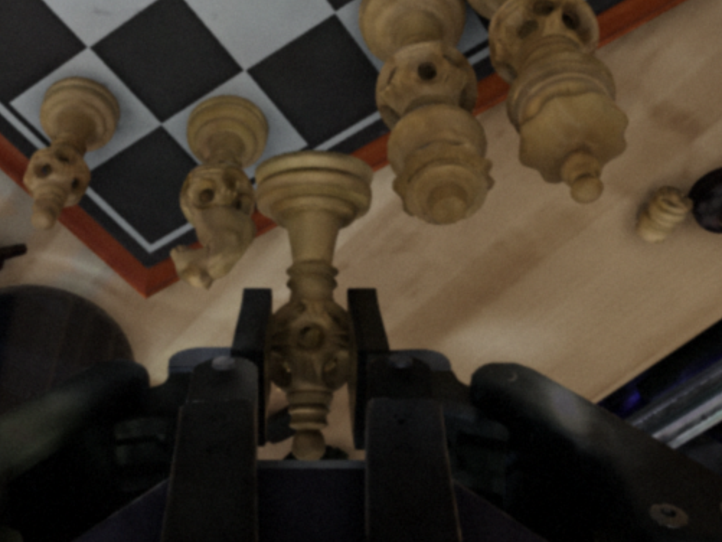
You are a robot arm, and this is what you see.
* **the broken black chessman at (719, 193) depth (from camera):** 39.3cm
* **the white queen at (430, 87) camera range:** 26.6cm
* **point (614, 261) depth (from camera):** 43.1cm
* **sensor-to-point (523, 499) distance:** 16.9cm
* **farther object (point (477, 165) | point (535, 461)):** Point (477, 165)
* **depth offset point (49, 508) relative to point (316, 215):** -5.2cm
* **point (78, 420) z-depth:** 15.1cm
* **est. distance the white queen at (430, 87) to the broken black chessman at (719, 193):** 18.2cm
